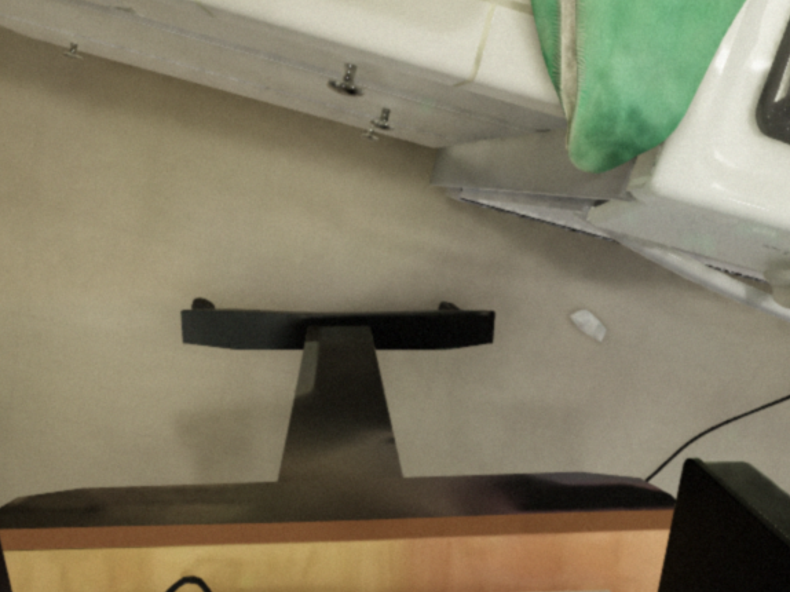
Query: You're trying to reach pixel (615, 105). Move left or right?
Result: Easy: right.
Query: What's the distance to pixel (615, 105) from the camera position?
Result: The camera is 334 millimeters from pixel (615, 105).
